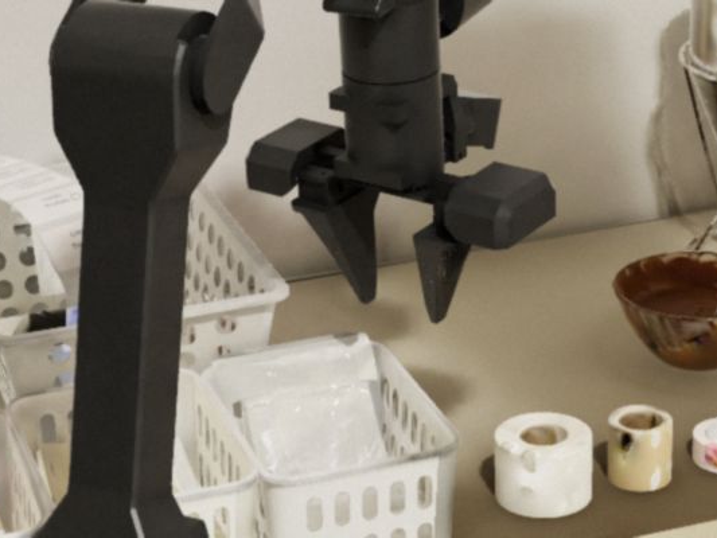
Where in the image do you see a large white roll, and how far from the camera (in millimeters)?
(526, 463), 1323 millimeters

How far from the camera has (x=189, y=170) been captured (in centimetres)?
100.7

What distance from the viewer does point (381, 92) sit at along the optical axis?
1.228 metres

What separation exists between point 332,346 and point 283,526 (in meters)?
0.172

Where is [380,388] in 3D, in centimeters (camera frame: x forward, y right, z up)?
(139.0, 1.4, -7.6)

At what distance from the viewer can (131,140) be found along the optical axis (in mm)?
993

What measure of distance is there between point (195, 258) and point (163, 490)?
0.506m

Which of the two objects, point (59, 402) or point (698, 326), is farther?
point (698, 326)

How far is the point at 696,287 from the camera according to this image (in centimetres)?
157.0

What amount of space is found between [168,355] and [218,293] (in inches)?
17.93

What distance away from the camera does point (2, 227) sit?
158.0 cm

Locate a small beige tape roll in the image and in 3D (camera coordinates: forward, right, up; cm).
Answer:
[632,467], at (135.5, 17.0, -12.3)

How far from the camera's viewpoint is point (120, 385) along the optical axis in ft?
3.346

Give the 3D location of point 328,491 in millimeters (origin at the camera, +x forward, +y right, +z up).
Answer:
(1239, -17, -126)

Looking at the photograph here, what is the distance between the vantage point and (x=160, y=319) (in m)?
1.021

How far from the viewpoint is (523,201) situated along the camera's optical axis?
1.221 meters

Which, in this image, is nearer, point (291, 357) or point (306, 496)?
point (306, 496)

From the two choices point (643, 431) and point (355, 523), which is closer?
point (355, 523)
